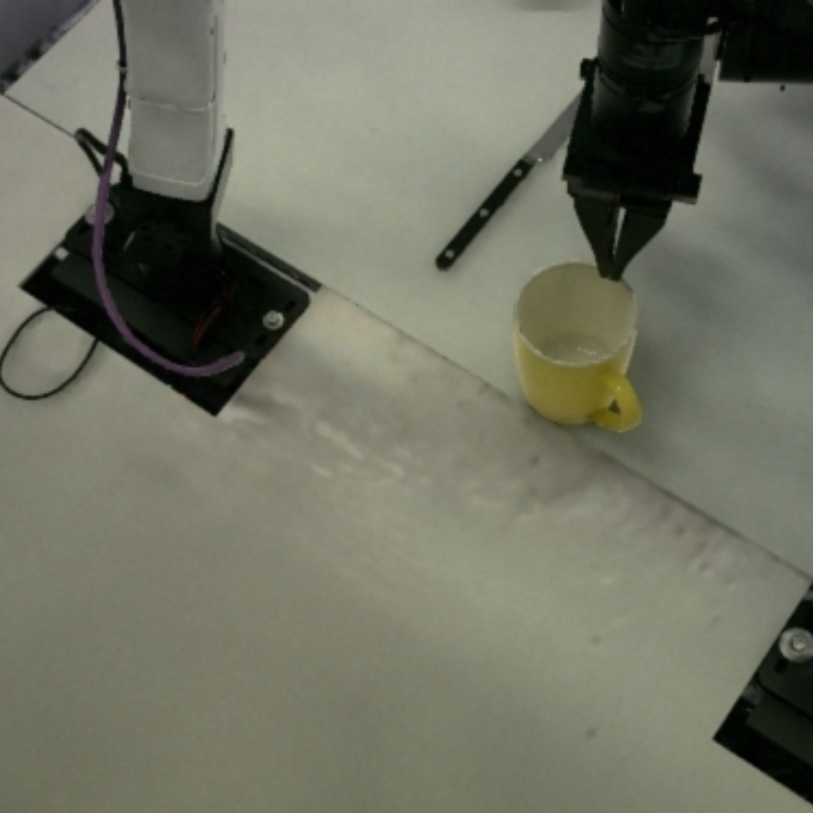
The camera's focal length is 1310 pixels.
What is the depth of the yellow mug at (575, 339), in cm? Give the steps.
Physical size ≈ 11.8 cm
Endpoints: (574, 259), (578, 423)
Apparent size = sqrt((578 - 574)^2 + (423 - 259)^2) = 164 px
Depth = focal length * physical size / apparent size = 1310 * 11.8 / 164 = 94.3 cm
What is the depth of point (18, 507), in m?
0.925
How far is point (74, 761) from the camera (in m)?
0.842
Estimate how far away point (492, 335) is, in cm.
96.8
